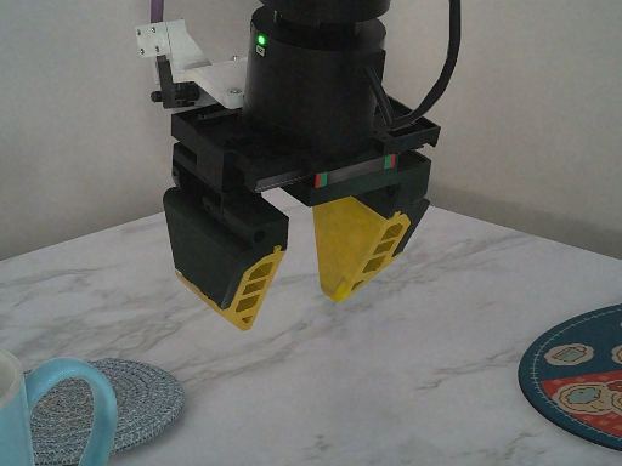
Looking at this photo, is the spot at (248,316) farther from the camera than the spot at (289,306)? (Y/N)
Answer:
N
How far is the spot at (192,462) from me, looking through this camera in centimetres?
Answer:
62.9 centimeters.
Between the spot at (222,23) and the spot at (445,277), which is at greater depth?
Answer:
The spot at (222,23).
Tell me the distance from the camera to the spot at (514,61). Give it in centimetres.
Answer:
95.4 centimeters or so.
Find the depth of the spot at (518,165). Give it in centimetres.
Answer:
97.8 centimeters.
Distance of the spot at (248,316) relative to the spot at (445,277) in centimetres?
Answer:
Approximately 22.7 centimeters.
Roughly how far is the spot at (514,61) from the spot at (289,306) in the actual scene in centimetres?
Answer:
That's roughly 27.1 centimeters.
